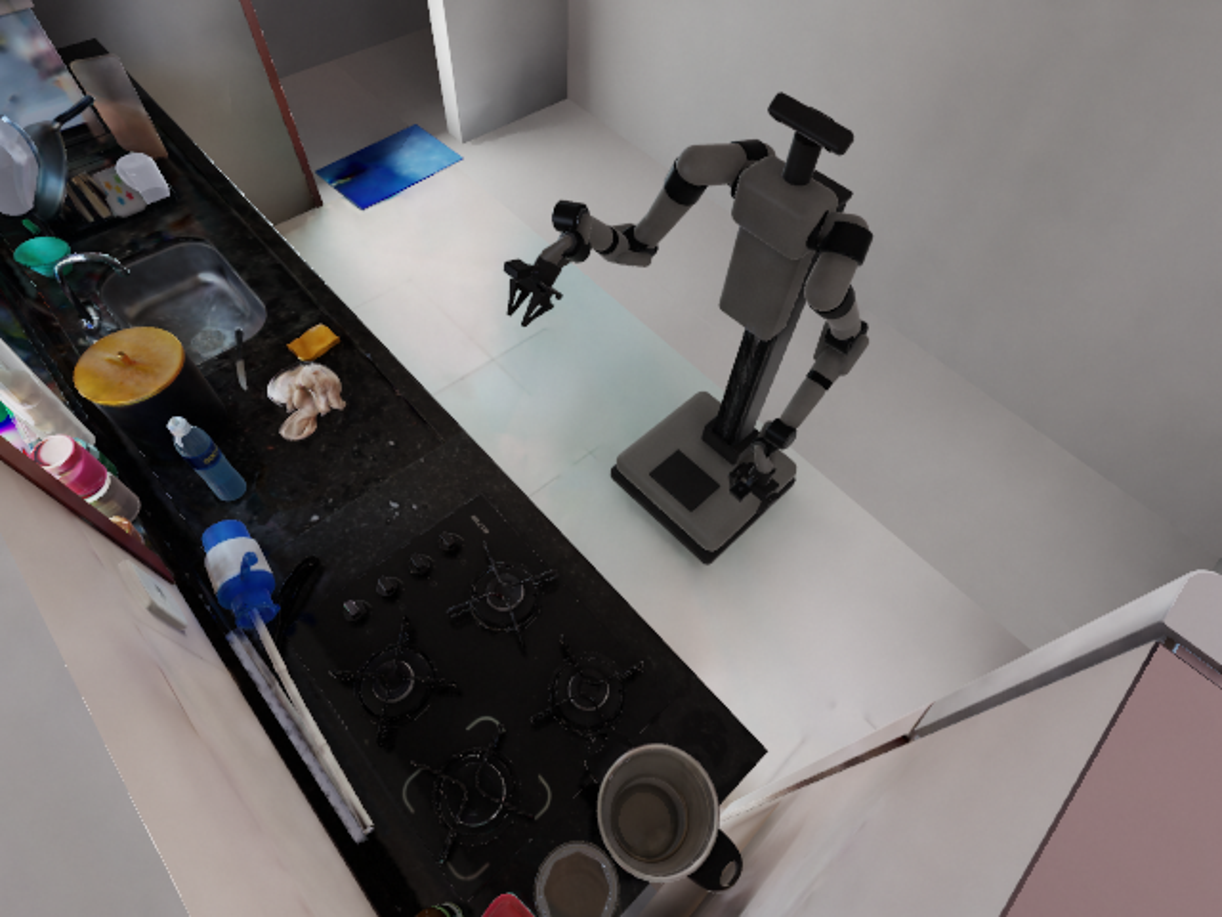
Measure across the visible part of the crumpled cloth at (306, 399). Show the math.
Actual size ≈ 15.3 cm
Opposite edges: (296, 363), (315, 427)
Size in the image = √((315 - 296)² + (427 - 363)²) = 67 px
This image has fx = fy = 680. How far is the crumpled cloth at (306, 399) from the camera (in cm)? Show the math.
Depth = focal length · actual size / size in the image = 680 · 15.3 / 67 = 155.3 cm
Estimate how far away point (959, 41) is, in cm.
218.4
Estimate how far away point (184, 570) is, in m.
1.20
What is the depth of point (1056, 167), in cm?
217.3
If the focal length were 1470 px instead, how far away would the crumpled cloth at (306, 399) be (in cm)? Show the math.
Depth = focal length · actual size / size in the image = 1470 · 15.3 / 67 = 335.7 cm
